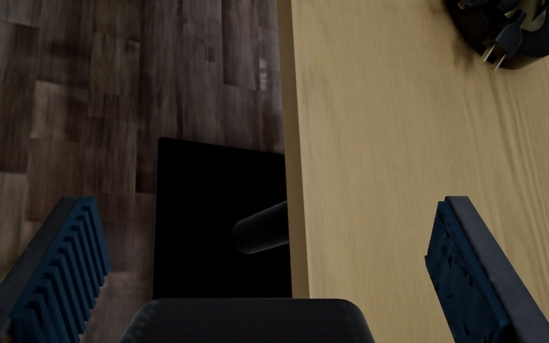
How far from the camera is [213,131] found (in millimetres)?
1115

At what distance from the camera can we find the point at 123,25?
42.42 inches

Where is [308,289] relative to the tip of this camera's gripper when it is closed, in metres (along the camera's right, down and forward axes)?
(0.022, 0.052, 0.153)

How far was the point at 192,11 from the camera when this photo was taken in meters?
1.18

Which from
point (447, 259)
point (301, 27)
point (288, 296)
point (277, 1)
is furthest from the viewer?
point (288, 296)

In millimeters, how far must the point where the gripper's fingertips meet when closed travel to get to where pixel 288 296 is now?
982

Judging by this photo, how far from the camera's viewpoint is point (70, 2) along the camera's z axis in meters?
1.03

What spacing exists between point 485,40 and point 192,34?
87.6 cm

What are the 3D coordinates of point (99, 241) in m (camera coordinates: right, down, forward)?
(-0.046, 0.019, 0.131)

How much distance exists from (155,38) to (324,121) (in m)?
0.88

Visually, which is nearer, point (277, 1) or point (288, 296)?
point (277, 1)

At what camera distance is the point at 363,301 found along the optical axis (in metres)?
0.30

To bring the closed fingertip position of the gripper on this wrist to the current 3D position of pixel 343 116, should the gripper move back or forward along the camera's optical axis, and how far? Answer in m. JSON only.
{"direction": "forward", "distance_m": 0.198}

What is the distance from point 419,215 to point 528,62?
0.20m

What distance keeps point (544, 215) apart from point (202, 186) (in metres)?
0.74

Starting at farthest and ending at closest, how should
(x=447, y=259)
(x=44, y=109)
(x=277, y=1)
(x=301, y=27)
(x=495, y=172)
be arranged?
(x=44, y=109) > (x=495, y=172) > (x=277, y=1) > (x=301, y=27) > (x=447, y=259)

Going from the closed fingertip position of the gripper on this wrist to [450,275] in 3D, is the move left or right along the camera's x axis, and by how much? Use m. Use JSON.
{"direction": "right", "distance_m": 0.045}

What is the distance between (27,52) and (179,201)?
0.42 metres

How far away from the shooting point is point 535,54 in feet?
1.38

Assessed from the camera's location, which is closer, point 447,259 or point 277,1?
point 447,259

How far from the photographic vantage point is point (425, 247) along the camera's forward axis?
1.101 feet

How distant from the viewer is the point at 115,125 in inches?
39.71

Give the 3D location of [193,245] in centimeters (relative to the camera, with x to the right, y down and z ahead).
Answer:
(-16.5, 15.2, 100.7)

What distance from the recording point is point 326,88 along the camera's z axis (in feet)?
1.09

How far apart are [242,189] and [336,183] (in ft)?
2.60

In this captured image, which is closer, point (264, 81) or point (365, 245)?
point (365, 245)

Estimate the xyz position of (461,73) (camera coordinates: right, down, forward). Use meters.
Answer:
(0.155, -0.082, 0.408)
